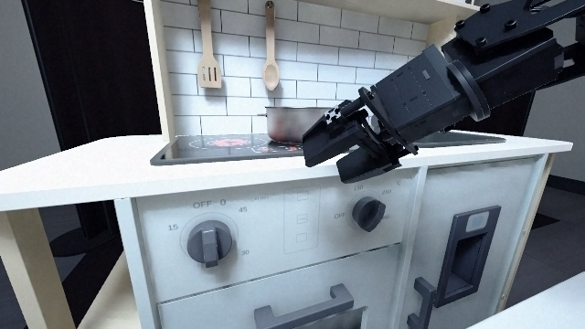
Prompt: How far away from the viewer does the oven knob seen at column 363, row 214 sit? In metres, please.
Response: approximately 0.253 m

Prompt: The spot at pixel column 280, row 260 vs the wooden slotted spatula seen at column 206, row 22: is the first one farther from the camera?
Response: nope

Prompt: Where along the depth axis is the spot at pixel column 326, row 206, counting from the camera? In metres, please.
Response: approximately 0.249 m

Prompt: What's the distance from my viewpoint to the wooden spoon seen at column 271, row 68? In metres, please.
Response: approximately 0.417 m

Prompt: Depth reading at the spot at pixel column 306, row 275? In metres, please.
Response: approximately 0.264 m

